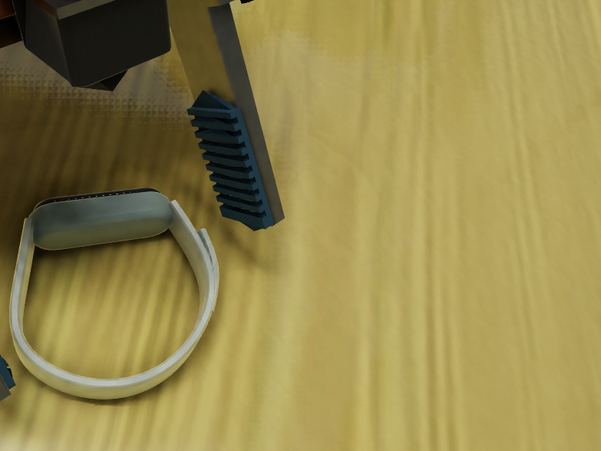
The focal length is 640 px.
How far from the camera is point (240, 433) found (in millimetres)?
205

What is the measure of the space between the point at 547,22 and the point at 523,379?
0.712 feet

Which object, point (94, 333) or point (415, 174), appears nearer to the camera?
point (94, 333)

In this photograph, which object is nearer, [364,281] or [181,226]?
[181,226]

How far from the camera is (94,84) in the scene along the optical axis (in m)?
0.132

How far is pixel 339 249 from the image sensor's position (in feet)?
0.823

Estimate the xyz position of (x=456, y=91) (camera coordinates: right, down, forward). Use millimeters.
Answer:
(76, -65, 317)

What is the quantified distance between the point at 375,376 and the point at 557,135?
168 mm

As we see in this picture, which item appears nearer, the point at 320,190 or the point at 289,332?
the point at 289,332

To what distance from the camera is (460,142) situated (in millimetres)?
300

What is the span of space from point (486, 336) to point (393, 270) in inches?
1.70

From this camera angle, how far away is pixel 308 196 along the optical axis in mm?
259

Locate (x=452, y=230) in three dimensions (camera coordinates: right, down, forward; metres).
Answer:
(0.063, 0.002, 0.273)

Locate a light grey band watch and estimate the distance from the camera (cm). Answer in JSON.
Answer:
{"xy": [76, 212], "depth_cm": 20.4}

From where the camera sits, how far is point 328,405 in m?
0.218

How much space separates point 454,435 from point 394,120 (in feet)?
0.455

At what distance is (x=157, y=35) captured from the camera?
12.9 centimetres

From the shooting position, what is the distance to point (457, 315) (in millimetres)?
253
